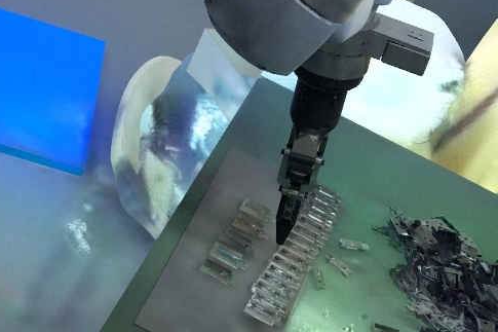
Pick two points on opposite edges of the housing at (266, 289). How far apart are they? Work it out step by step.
True size ≈ 3.6 cm
Edge pixels: (253, 283), (287, 300)
Apparent size = √((287 − 253)² + (300 − 283)²) = 38 px
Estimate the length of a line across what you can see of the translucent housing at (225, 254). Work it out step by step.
True size ≈ 3.9 cm
Edge pixels: (212, 248), (247, 265)
Apparent size = √((247 − 212)² + (265 − 248)²) = 39 px
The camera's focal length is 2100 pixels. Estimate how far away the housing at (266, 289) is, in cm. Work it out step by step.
Distance = focal length × true size / apparent size = 2100 × 3.6 / 38 = 198.9 cm
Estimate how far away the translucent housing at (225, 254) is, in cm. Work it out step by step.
Distance = focal length × true size / apparent size = 2100 × 3.9 / 39 = 210.0 cm
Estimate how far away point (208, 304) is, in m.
2.002
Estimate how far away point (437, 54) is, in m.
3.594
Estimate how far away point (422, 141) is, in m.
3.400
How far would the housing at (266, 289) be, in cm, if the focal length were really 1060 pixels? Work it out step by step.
Distance = focal length × true size / apparent size = 1060 × 3.6 / 38 = 100.4 cm
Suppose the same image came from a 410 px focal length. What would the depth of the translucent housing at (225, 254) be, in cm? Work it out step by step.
Distance = focal length × true size / apparent size = 410 × 3.9 / 39 = 41.0 cm
